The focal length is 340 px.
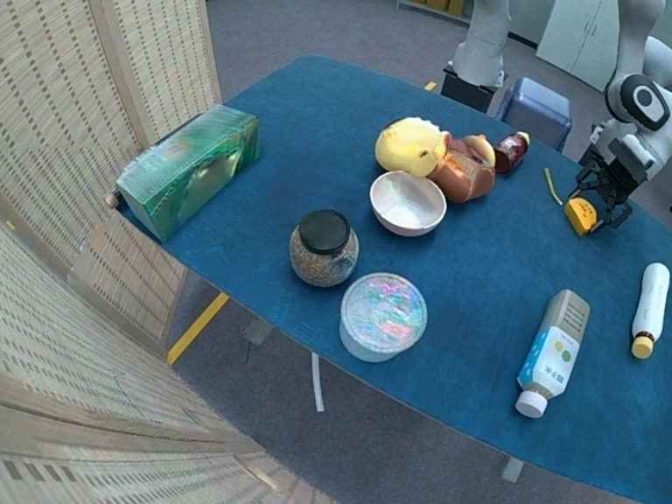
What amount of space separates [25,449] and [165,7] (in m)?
1.026

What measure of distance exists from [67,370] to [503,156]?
30.21 inches

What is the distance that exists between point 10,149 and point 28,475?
0.568 m

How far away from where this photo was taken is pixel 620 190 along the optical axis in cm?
48.0

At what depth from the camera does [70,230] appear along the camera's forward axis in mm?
566

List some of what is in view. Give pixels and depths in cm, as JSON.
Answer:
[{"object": "plush toy", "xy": [472, 173], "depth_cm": 48.6}, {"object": "yellow tape measure", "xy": [585, 219], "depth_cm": 53.8}, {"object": "green box", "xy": [209, 175], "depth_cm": 51.9}, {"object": "square bottle", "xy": [556, 328], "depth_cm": 38.8}]

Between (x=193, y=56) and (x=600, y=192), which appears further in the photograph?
(x=193, y=56)

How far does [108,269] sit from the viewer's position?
72.0 cm

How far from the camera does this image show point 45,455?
118 mm

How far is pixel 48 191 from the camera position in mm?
483

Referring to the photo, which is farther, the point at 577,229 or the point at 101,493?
the point at 577,229

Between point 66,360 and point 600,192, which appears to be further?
point 600,192

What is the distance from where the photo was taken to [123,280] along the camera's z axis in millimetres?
796

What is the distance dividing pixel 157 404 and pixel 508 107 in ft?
3.710

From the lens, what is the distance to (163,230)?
1.583 feet

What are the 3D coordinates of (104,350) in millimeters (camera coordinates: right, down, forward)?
(-395, 168, 460)

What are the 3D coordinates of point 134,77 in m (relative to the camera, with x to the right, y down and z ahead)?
(-0.521, -0.451, 0.675)

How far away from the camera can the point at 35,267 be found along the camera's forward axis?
1.381 ft
